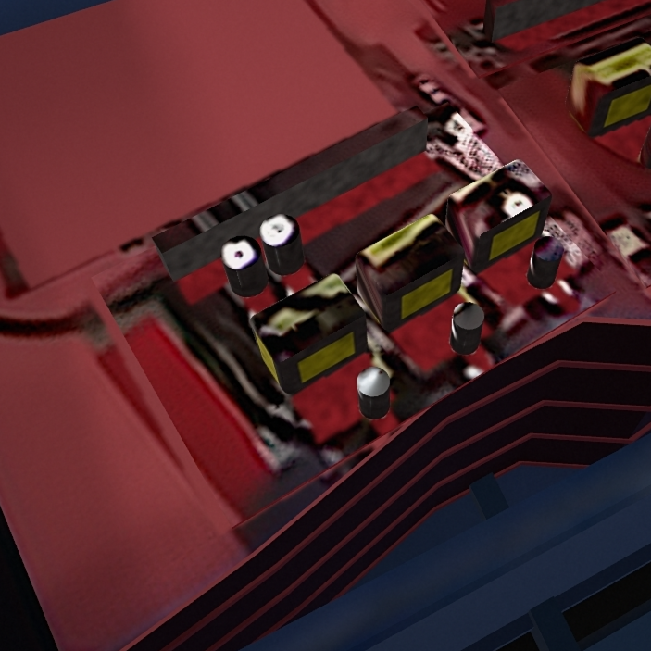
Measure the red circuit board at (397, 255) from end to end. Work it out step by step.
Physical size: about 17.3 cm
Endpoints: (161, 402), (533, 172)
Size in pixels = sqrt((533 - 161)^2 + (402 - 172)^2) = 437 px
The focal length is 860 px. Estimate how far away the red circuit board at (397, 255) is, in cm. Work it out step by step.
Depth = focal length * physical size / size in pixels = 860 * 17.3 / 437 = 34.0 cm
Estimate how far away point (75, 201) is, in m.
0.376
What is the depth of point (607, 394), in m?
0.427
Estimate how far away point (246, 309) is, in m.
0.349
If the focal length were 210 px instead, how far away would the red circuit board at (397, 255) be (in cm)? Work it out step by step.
Depth = focal length * physical size / size in pixels = 210 * 17.3 / 437 = 8.3 cm
